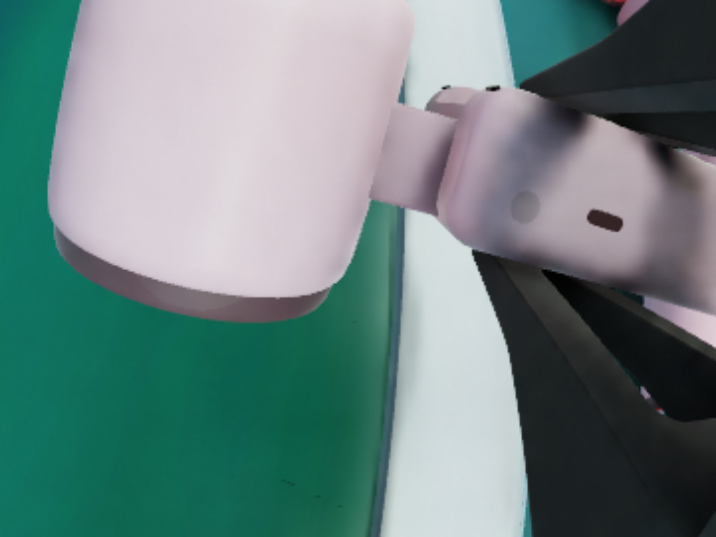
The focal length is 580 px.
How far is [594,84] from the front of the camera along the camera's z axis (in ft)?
0.229

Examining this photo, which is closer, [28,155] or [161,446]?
[161,446]

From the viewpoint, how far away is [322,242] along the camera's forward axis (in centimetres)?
8.9

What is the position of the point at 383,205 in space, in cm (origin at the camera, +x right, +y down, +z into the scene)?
(1.1, -2.7, 24.5)

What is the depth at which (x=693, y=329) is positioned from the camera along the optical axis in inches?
7.55

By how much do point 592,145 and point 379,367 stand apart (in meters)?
0.150

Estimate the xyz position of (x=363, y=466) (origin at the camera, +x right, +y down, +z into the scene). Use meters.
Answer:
(0.004, 0.075, 0.210)

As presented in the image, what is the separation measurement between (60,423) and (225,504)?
70mm

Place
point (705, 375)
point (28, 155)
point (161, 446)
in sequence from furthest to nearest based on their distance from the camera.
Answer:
1. point (28, 155)
2. point (161, 446)
3. point (705, 375)

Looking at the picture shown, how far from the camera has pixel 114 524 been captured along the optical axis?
186 millimetres

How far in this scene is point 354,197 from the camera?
0.300ft

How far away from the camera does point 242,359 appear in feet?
0.703

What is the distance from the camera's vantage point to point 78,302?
0.683 ft

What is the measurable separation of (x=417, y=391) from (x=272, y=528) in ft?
0.241

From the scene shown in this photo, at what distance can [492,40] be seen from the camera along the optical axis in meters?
0.274

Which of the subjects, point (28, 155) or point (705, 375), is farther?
point (28, 155)

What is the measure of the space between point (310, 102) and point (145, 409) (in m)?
0.163
